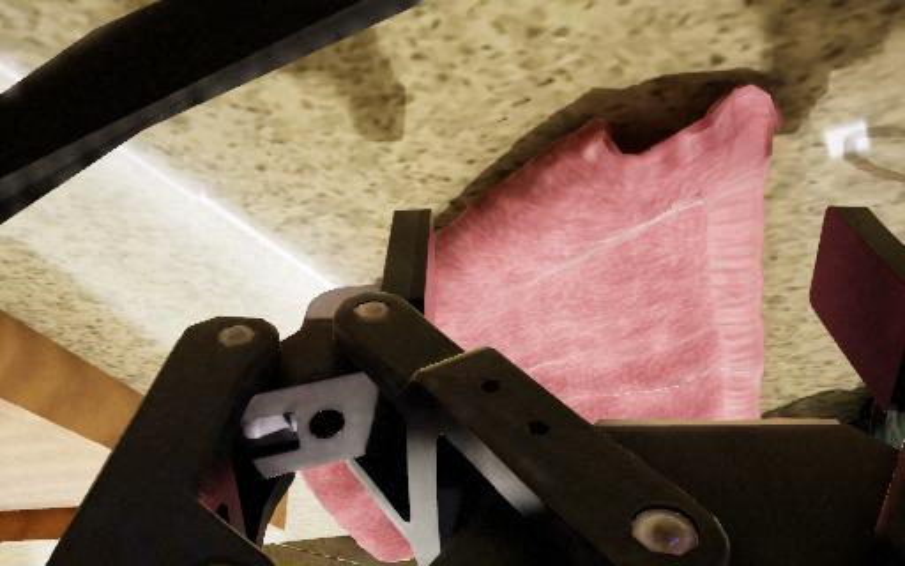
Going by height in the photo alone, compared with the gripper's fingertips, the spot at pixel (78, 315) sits lower.
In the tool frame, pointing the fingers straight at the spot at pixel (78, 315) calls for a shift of 0.148 m left and 0.058 m down.
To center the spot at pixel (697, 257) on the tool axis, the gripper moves 0.029 m right and 0.025 m down.
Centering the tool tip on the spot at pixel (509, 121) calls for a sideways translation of 0.022 m left.
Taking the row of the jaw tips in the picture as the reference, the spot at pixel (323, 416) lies below it.
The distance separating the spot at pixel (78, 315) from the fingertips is 0.172 m.
